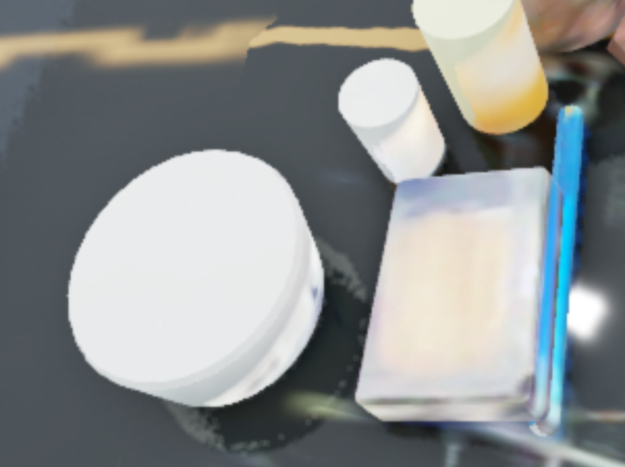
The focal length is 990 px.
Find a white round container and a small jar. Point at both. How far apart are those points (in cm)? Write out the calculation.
White round container: pixel (273, 360), depth ≈ 43.5 cm
Small jar: pixel (513, 92), depth ≈ 45.7 cm
Difference across the image ≈ 16.1 cm
Depth difference = 45.7 - 43.5 = 2.2 cm
Total distance = √(difference across the image² + depth difference²) = √(16.1² + 2.2²) = 16.2 cm
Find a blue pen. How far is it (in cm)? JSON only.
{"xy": [565, 148], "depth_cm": 44.8}
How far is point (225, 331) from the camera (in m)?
0.418
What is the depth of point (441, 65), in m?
0.453
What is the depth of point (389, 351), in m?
0.412
